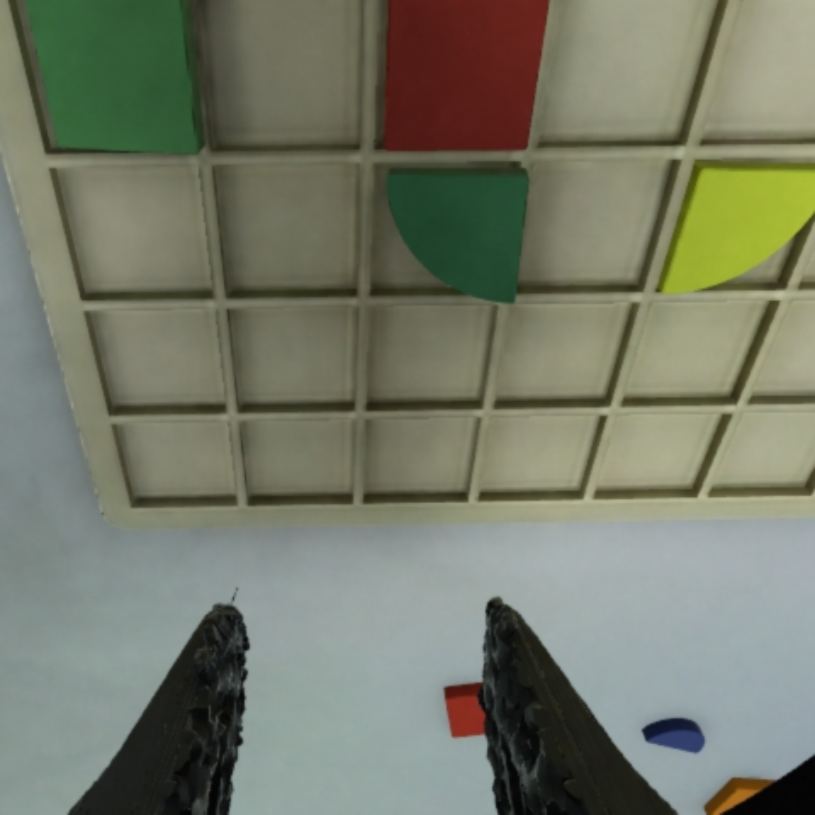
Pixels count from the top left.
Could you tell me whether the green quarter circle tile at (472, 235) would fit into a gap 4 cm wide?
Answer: Yes
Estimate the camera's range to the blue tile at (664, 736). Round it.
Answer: About 26 cm
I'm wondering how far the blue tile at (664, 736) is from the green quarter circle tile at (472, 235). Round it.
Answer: About 21 cm
